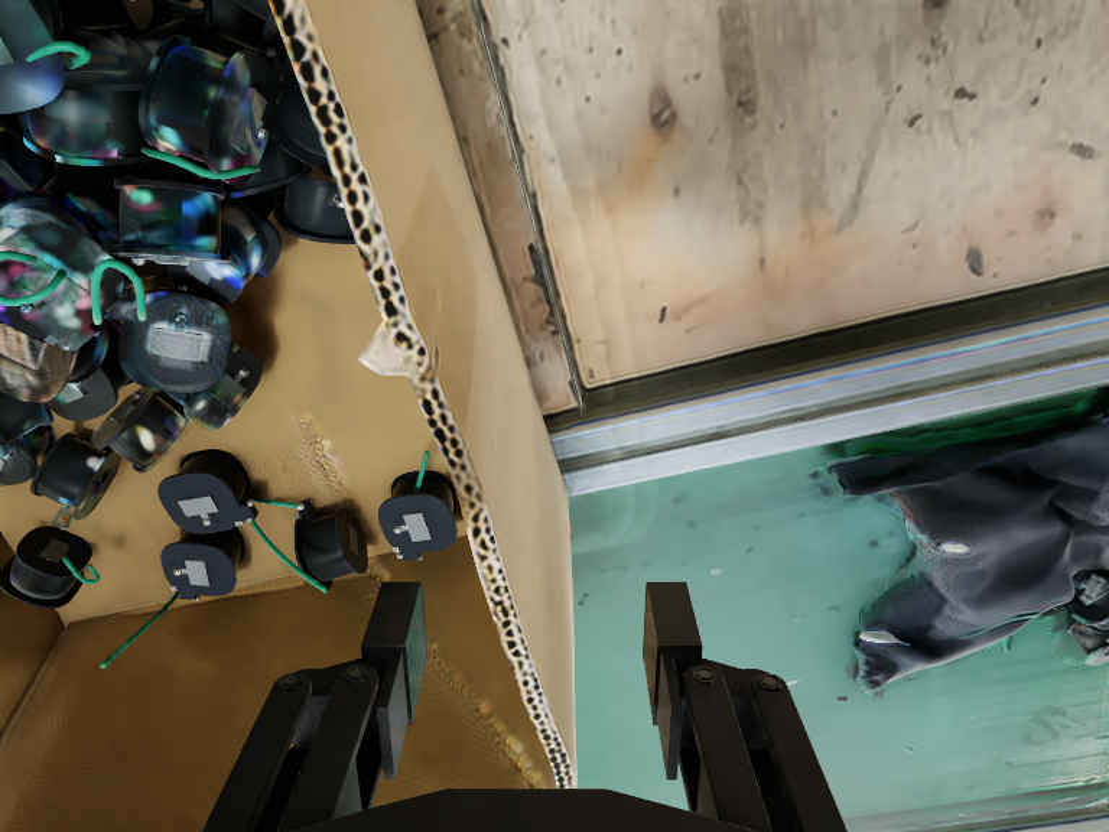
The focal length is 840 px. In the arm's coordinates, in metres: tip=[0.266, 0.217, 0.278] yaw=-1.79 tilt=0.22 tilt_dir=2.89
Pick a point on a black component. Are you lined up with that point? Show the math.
Black component: at (202, 559)
Going straight down, the gripper lands at: (549, 189)
Gap right in the image ≈ -0.166 m
Gap up in the image ≈ -0.163 m
Image right, in the arm's axes = (cos(yaw), sin(yaw)) = (cos(-1.79), sin(-1.79)) = (-0.217, -0.976)
Image up, in the arm's axes = (-sin(yaw), cos(yaw)) = (0.976, -0.217)
Move = gap right · image right + gap up · image up = -0.166 · (-0.217, -0.976) + (-0.163) · (0.976, -0.217) = (-0.123, 0.197) m
New position = tip + move = (0.266, 0.217) + (-0.123, 0.197) = (0.143, 0.414) m
Length of the move = √((-0.123)² + 0.197²) = 0.232 m
Lined up (within 0.02 m)? 0.232 ≥ 0.02, so no
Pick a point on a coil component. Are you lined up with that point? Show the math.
Coil component: at (230, 123)
Going straight down, the gripper lands at: (549, 189)
Gap right in the image ≈ -0.086 m
Gap up in the image ≈ 0.060 m
Image right, in the arm's axes = (cos(yaw), sin(yaw)) = (cos(-1.79), sin(-1.79)) = (-0.217, -0.976)
Image up, in the arm's axes = (-sin(yaw), cos(yaw)) = (0.976, -0.217)
Move = gap right · image right + gap up · image up = -0.086 · (-0.217, -0.976) + 0.060 · (0.976, -0.217) = (0.077, 0.071) m
New position = tip + move = (0.266, 0.217) + (0.077, 0.071) = (0.343, 0.288) m
Length of the move = √(0.077² + 0.071²) = 0.105 m
Lined up (within 0.02 m)? 0.105 ≥ 0.02, so no
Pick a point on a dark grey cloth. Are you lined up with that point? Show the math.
Dark grey cloth: at (947, 603)
Going straight down, the gripper lands at: (549, 189)
Gap right in the image ≈ 0.223 m
Gap up in the image ≈ -0.227 m
Image right, in the arm's axes = (cos(yaw), sin(yaw)) = (cos(-1.79), sin(-1.79)) = (-0.217, -0.976)
Image up, in the arm's axes = (-sin(yaw), cos(yaw)) = (0.976, -0.217)
Move = gap right · image right + gap up · image up = 0.223 · (-0.217, -0.976) + (-0.227) · (0.976, -0.217) = (-0.270, -0.168) m
New position = tip + move = (0.266, 0.217) + (-0.270, -0.168) = (-0.004, 0.049) m
Length of the move = √((-0.270)² + (-0.168)²) = 0.318 m
Lined up (within 0.02 m)? 0.318 ≥ 0.02, so no
